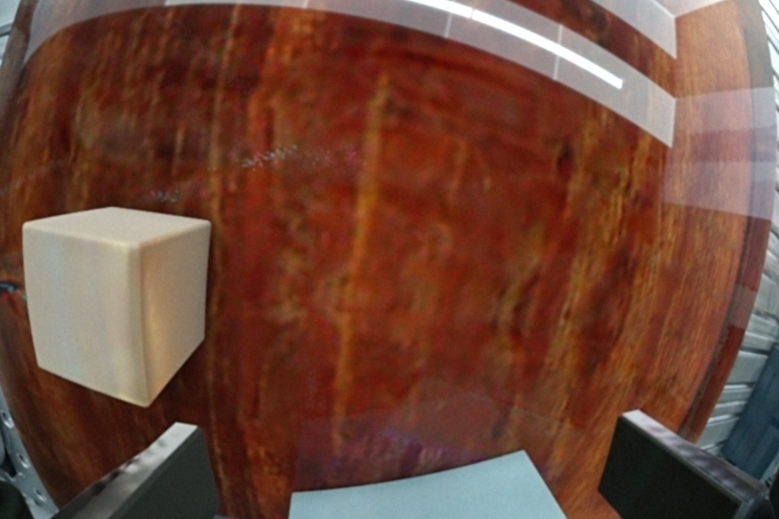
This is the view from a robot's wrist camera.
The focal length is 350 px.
<question>How big is the sideways gap from the hand to the light brown block, and which way?</question>
<answer>left by 76 millimeters</answer>
<question>you need to point at the light brown block - up or down in your camera picture?</question>
<answer>up</answer>
<question>From fingertips to the spot at pixel (x=2, y=379), what's the distance?</question>
<answer>~269 millimeters</answer>
<question>Would the gripper have to move left or right to meet the spot at pixel (x=12, y=385)?</question>
<answer>left</answer>
<question>Which way must you shift to be aligned with the spot at pixel (x=366, y=450): left or right?</question>
<answer>left</answer>
<question>How far back from the lens is the spot at pixel (x=12, y=385)?</question>
<answer>~134 millimeters</answer>
